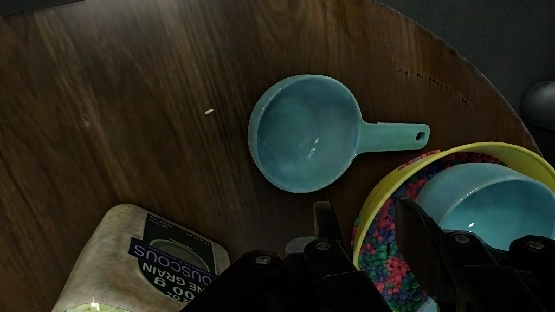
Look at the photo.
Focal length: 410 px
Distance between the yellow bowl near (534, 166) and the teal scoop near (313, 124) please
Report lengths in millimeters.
159 mm
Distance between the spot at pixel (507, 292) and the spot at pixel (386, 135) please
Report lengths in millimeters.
218 mm
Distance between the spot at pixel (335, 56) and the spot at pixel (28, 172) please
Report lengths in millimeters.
230 mm
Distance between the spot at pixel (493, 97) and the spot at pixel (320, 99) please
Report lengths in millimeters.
151 mm
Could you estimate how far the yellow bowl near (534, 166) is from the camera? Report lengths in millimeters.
287 mm
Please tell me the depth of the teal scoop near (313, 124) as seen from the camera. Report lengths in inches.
12.0 in
